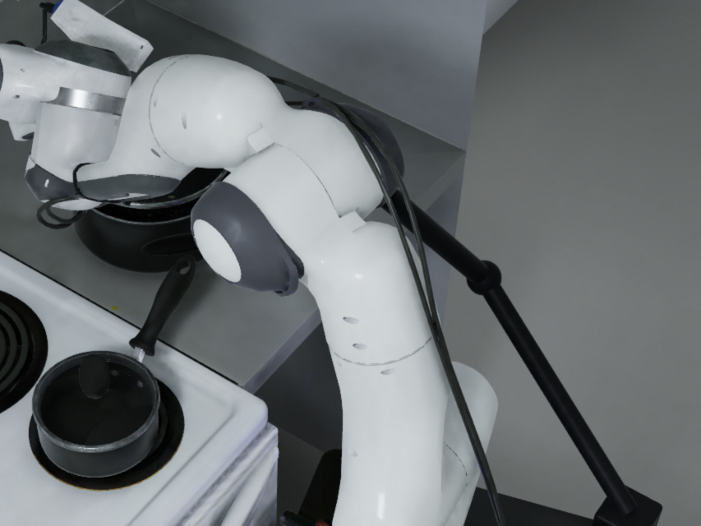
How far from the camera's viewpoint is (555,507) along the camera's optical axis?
9.718 ft

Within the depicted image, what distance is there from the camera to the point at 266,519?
2078mm

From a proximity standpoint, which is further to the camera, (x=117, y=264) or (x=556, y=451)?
(x=556, y=451)

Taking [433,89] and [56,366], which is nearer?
[56,366]

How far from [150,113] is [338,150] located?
197 millimetres

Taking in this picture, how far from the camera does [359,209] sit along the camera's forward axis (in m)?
1.443

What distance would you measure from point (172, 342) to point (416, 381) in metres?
0.621

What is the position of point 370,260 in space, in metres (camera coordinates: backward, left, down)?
(-1.391, -0.018, -0.003)

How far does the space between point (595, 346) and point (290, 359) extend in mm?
724

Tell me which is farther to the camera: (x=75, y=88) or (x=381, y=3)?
(x=381, y=3)

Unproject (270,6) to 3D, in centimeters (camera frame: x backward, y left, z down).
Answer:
(-234.1, 12.1, -38.9)

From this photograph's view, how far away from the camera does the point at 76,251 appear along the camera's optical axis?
210.8 centimetres

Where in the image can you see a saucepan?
[62, 459]

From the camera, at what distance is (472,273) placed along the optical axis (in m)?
2.017

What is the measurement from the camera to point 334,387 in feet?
9.410

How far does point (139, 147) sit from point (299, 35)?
851 mm

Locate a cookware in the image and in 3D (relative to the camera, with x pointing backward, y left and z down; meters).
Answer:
[96,394], at (-1.787, 0.294, 0.152)

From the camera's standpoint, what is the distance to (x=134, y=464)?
1.843 meters

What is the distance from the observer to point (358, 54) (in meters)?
2.294
